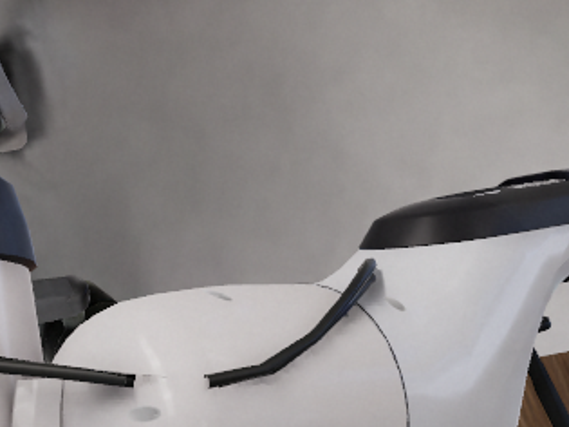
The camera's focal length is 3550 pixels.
Let me know the depth of the point at column 504, row 94. Answer in a sentence.

The point at column 504, row 94 has a depth from the camera of 3.08 metres.

Quick one: the point at column 423, row 236 or the point at column 233, row 236, which is farther out from the camera? Answer in a sentence.

Of the point at column 233, row 236 and the point at column 423, row 236, the one sitting further away is the point at column 233, row 236.

In this picture, how far from the camera is the point at column 65, row 308? Answer in a sentence.

As far as I can tell, the point at column 65, row 308 is 2.77 metres from the camera.

